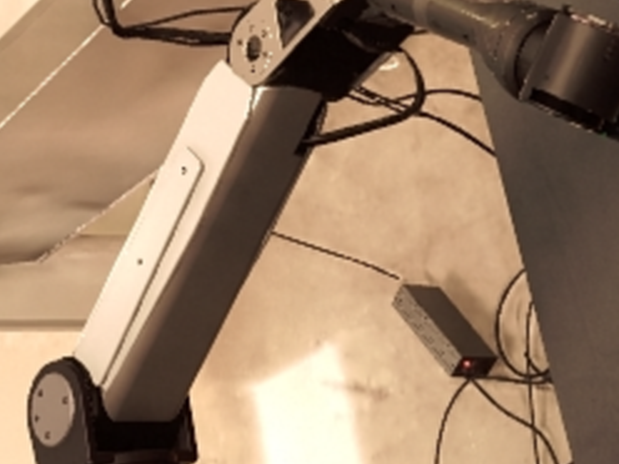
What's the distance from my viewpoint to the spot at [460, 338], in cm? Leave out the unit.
278
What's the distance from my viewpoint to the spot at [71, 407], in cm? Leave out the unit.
124
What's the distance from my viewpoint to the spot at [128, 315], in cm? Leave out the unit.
122
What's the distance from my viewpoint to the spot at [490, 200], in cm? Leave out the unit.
284
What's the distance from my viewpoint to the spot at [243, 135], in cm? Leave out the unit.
115
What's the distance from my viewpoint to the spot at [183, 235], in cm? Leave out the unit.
119
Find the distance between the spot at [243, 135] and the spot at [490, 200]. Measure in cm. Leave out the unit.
173
